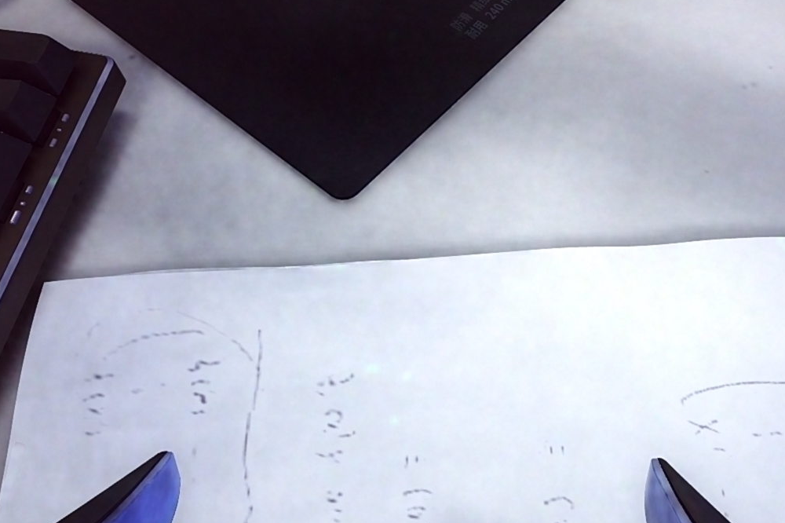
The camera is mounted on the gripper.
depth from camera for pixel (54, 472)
Approx. 15.7 cm
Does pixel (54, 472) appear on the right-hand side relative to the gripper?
No
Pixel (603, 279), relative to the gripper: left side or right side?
Right
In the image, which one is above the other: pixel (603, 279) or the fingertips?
Pixel (603, 279)
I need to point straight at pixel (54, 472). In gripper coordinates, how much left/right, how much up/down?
Left: 11.0 cm; down: 4.1 cm
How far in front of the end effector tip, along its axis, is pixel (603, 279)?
Approx. 8.6 cm
